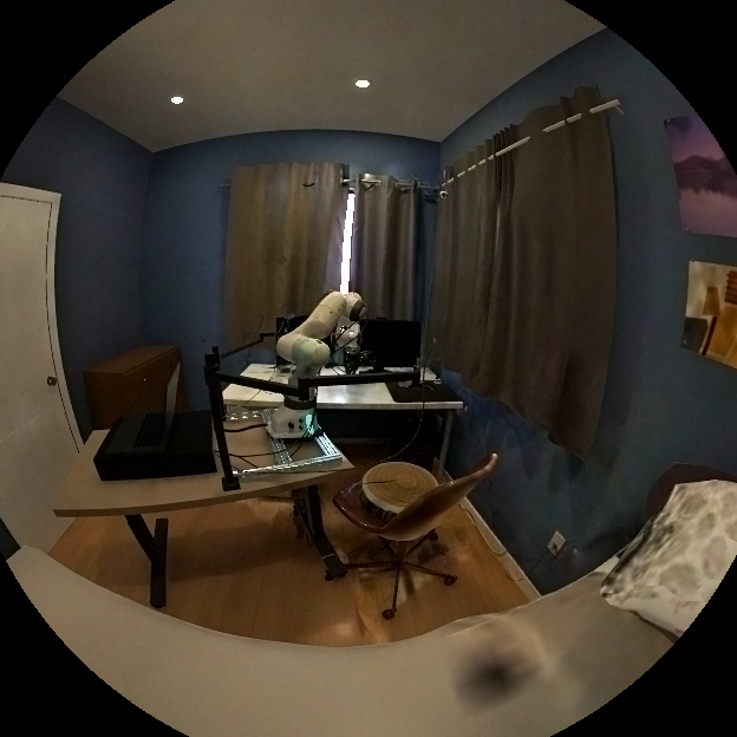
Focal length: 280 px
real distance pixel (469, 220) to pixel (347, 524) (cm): 207.1
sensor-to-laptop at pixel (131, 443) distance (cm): 74.2
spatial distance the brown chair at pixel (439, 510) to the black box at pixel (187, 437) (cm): 94.7
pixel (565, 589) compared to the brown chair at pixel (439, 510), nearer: pixel (565, 589)
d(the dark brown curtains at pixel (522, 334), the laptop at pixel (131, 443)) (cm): 163.9
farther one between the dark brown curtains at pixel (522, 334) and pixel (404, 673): dark brown curtains at pixel (522, 334)
